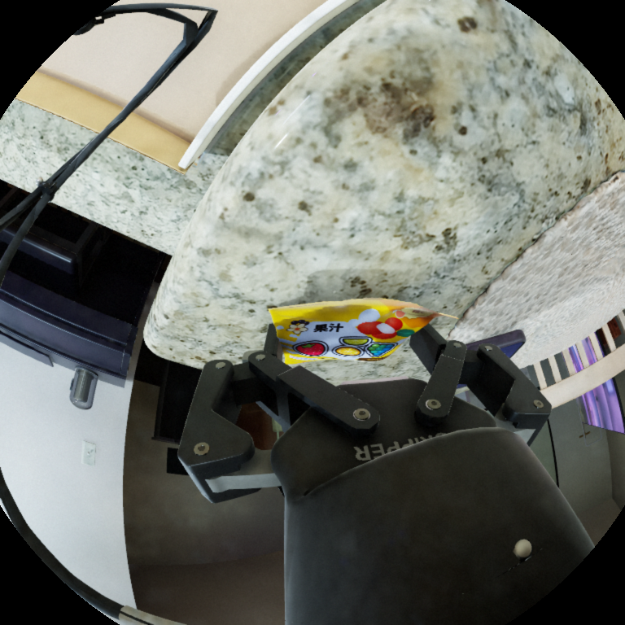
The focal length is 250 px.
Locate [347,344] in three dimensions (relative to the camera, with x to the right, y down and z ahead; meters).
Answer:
(0.020, 0.018, 0.143)

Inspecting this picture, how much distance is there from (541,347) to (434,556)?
363 millimetres

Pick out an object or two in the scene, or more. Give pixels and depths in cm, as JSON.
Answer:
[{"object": "multicoloured sachet", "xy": [318, 335], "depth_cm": 13.5}, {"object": "chair", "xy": [561, 387], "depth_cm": 38.0}]

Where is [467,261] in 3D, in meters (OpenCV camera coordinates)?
(0.081, -0.027, 0.113)

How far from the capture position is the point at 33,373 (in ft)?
2.11

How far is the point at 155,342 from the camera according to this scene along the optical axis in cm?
17.4

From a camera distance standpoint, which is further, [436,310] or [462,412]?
[436,310]

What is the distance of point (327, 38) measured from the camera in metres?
0.09

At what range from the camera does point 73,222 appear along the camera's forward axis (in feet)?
2.96

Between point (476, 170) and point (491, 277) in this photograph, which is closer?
point (476, 170)

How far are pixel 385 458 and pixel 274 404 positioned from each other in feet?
0.26

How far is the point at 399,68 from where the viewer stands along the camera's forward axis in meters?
0.04

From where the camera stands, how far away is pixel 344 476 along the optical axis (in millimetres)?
43

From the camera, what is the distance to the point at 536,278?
0.385 feet

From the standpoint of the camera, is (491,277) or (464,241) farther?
(491,277)

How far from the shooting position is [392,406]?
8.5 centimetres

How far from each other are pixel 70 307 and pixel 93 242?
68.1 centimetres

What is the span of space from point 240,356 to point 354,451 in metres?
0.15
